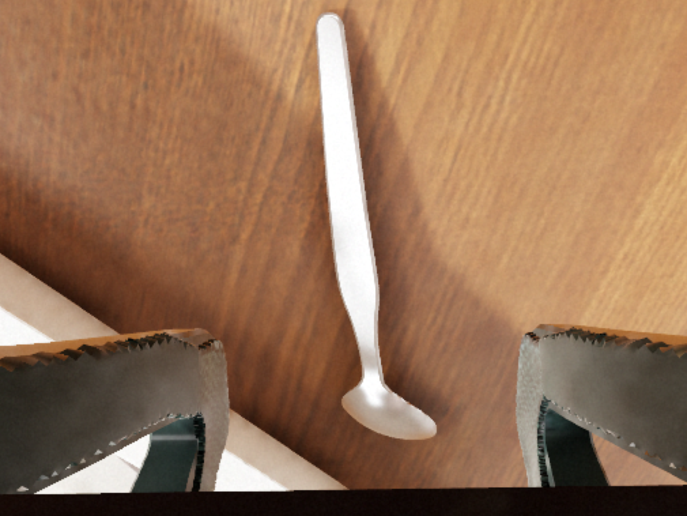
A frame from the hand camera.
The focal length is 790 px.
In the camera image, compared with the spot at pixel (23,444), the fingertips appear higher.
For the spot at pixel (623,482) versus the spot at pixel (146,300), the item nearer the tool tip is the spot at pixel (146,300).
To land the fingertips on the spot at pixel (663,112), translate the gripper 0.07m right, 0.02m up and 0.10m forward.
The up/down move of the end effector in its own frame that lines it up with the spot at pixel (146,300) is 0.03m down.
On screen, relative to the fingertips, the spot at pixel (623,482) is lower.
